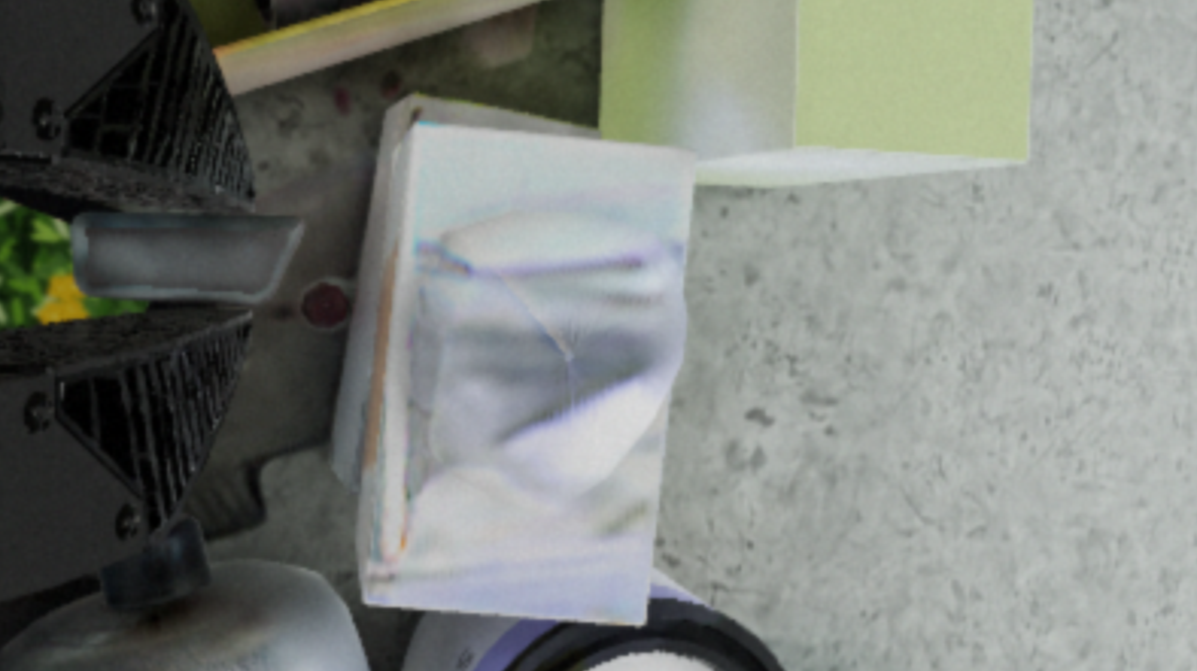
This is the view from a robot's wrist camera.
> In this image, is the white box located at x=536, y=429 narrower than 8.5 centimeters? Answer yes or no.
Yes
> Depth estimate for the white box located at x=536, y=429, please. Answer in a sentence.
The depth is 25 centimeters.
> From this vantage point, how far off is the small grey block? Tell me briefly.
Estimated at 19 centimeters.
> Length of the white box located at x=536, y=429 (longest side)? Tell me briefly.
Around 10 centimeters long.
